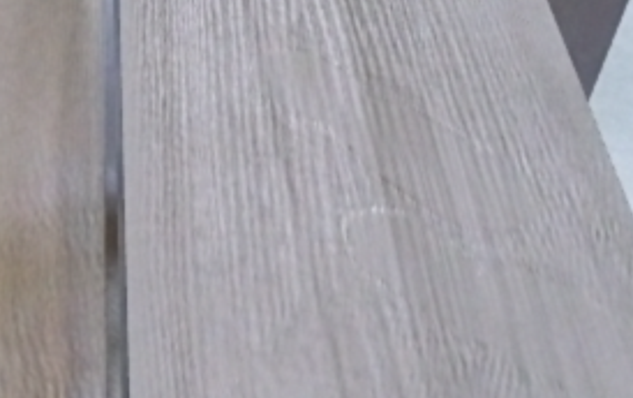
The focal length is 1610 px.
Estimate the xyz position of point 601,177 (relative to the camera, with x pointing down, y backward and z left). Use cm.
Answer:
(-0.9, -65.4, -11.3)

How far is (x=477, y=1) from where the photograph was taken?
0.743 metres

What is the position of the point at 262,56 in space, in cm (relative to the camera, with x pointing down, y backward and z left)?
(-5.9, -67.1, 2.3)

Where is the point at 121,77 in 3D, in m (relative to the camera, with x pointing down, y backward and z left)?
(-0.049, -0.638, 0.078)

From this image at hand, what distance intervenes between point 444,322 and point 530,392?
0.128 feet

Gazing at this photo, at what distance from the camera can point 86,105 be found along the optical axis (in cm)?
83.6

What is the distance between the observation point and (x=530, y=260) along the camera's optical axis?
60.2cm

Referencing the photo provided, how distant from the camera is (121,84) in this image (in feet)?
2.083

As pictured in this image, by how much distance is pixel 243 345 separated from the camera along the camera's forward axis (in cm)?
53.3

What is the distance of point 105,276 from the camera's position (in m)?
0.730

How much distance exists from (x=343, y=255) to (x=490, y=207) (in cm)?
7.2

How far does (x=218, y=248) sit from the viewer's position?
56.9 cm

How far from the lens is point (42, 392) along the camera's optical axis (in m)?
0.670

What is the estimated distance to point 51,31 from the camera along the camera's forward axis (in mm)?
882

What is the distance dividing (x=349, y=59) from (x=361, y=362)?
7.22 inches
